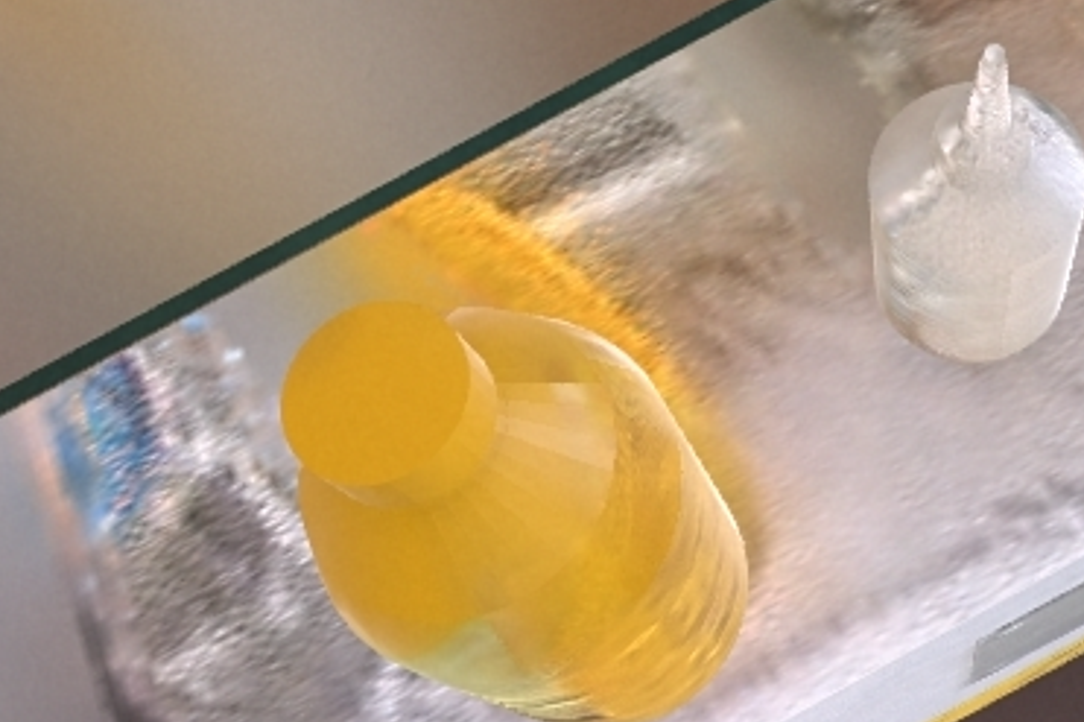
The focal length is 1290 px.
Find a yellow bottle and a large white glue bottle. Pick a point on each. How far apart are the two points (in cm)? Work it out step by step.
Yellow bottle: pixel (568, 597), depth ≈ 24.2 cm
Large white glue bottle: pixel (968, 267), depth ≈ 30.6 cm
Difference across the image ≈ 11.2 cm
Depth difference = 30.6 - 24.2 = 6.4 cm
Straight-line distance = √(difference across the image² + depth difference²) = √(11.2² + 6.4²) = 12.9 cm
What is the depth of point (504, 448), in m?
0.23
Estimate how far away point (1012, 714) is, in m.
0.75
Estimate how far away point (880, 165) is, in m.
0.32
